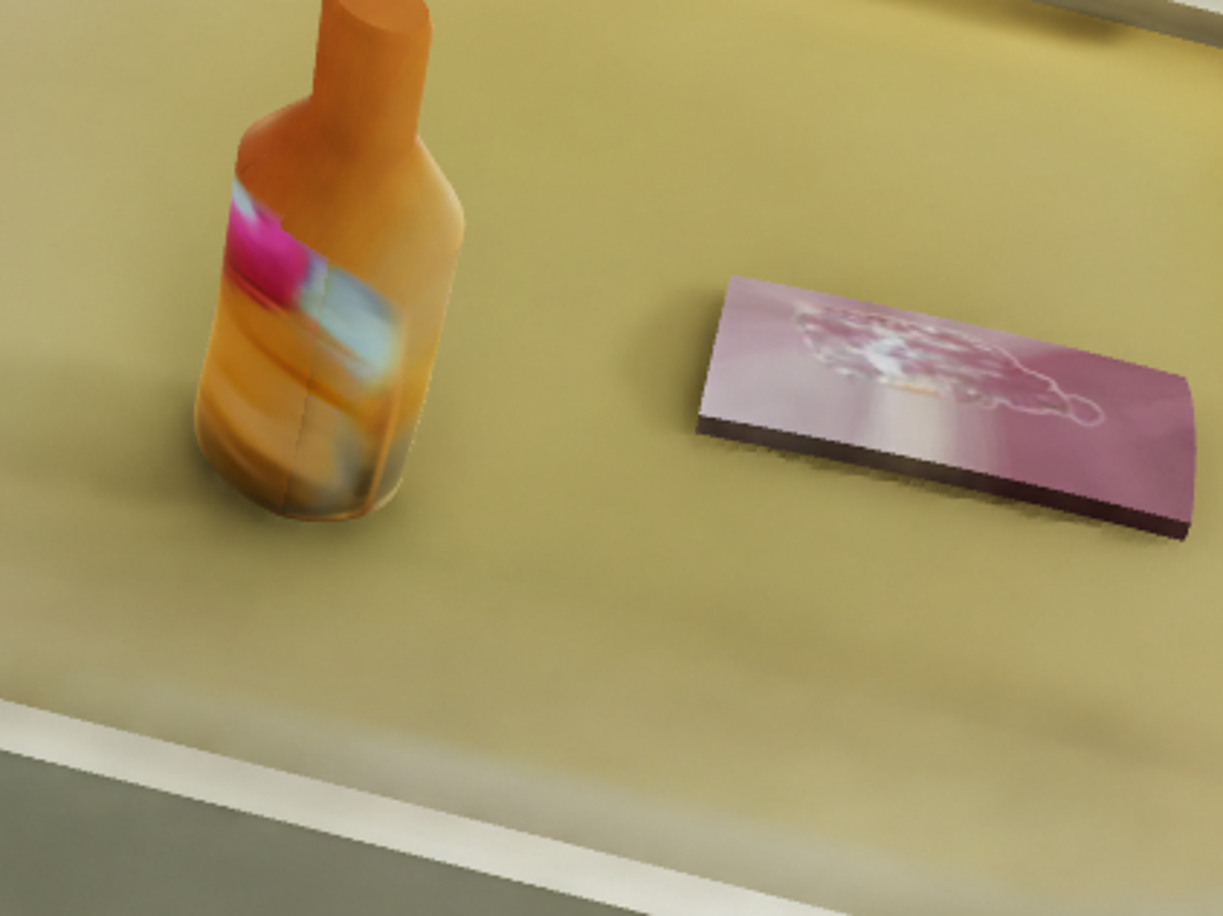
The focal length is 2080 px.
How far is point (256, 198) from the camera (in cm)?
21.4
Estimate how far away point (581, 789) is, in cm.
22.0
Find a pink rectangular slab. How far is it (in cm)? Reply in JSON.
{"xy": [902, 381], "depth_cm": 26.8}
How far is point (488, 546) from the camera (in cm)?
24.3
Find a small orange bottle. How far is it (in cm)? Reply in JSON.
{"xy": [299, 346], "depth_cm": 22.3}
